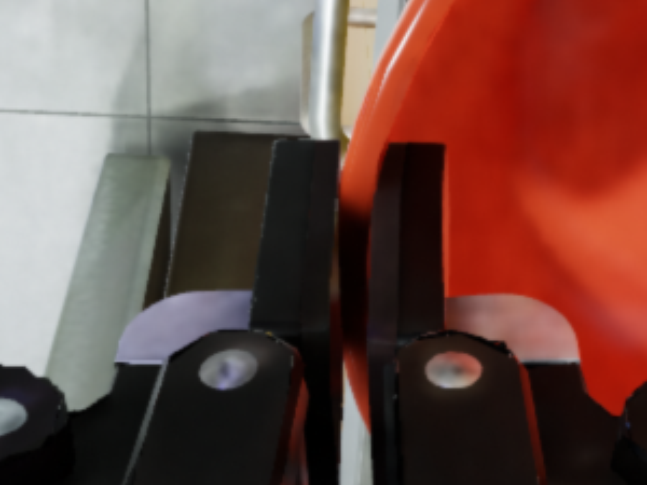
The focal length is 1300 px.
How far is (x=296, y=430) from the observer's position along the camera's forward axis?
10.6cm

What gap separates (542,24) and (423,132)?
0.024 m

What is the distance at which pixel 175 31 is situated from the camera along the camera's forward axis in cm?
112.1

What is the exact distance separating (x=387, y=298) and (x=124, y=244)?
2.996ft

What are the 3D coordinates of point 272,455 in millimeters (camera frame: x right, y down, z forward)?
(-4, 16, 98)

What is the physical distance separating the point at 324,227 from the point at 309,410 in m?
0.019

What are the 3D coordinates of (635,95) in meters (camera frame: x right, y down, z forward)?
(0.044, -0.021, 0.181)

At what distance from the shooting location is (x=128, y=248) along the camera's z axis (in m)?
1.014

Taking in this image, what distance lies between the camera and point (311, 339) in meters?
0.116

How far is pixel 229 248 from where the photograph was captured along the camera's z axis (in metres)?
1.019

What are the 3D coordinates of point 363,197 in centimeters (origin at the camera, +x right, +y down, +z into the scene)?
(0.4, -0.5, 13.4)

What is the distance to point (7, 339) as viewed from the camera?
1.310m

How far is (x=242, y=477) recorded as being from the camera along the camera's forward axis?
0.097 m

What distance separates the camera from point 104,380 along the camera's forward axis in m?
0.889

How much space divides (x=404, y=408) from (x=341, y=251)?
0.038m

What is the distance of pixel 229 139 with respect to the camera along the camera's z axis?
3.798ft
